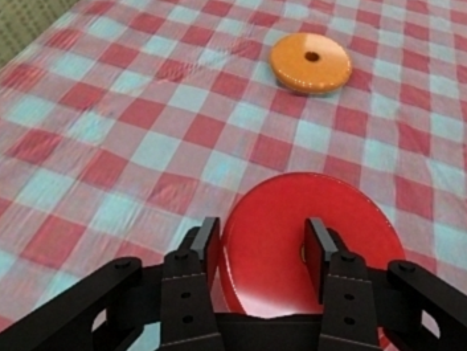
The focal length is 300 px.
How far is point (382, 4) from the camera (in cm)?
41.0
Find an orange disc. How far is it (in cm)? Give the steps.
Pixel: (326, 68)
Opposite edges: (269, 63), (351, 63)
Size in pixels = 351 - 269 = 82 px
True size: about 8.5 cm
Depth = focal length * true size / size in pixels = 300 * 8.5 / 82 = 31.1 cm
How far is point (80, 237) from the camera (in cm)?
21.2
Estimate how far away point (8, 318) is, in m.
0.182
